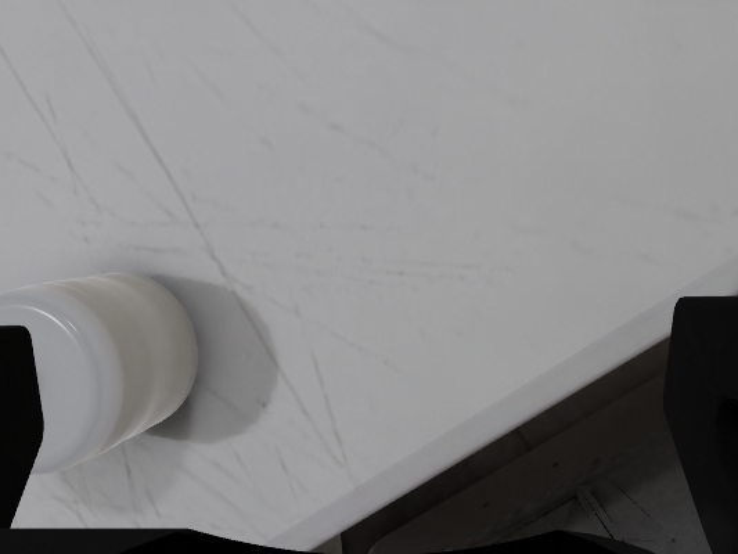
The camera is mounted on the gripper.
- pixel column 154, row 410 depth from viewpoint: 0.259 m
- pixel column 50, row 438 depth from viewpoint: 0.231 m
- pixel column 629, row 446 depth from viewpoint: 0.733 m
